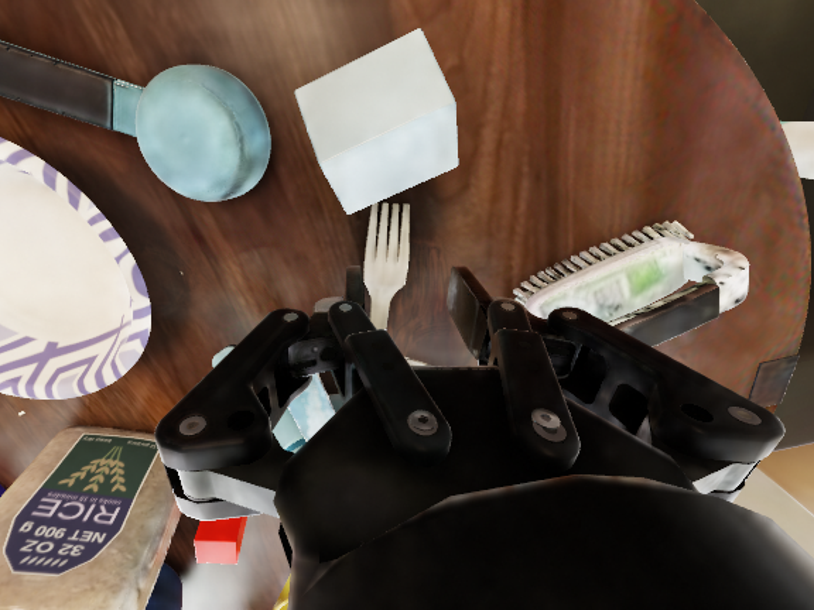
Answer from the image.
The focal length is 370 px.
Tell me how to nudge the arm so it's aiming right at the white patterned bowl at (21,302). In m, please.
To center the white patterned bowl at (21,302) on the tool axis, the gripper moves 0.229 meters left and 0.035 meters down.
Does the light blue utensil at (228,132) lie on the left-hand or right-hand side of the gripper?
The side of the gripper that the light blue utensil at (228,132) is on is the left.
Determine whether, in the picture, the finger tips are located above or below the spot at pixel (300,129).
The finger tips appear below the spot at pixel (300,129) in the picture.
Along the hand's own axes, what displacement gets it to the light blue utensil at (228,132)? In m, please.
Using the gripper's own axes, the move from the fingertips to the light blue utensil at (228,132) is 0.078 meters left, 0.063 meters up and 0.024 meters forward.
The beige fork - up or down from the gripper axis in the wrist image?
For the fingers to point right at the beige fork, the wrist-cam view says move down.
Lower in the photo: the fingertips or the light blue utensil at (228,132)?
In the photo, the fingertips appear lower than the light blue utensil at (228,132).
